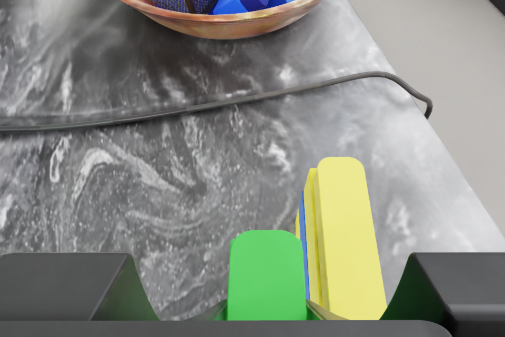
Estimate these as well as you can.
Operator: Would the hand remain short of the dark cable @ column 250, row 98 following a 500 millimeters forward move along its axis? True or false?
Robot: false
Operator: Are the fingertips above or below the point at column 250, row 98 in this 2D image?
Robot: below
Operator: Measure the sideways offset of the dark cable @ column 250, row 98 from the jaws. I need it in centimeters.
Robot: 1.5 centimeters left
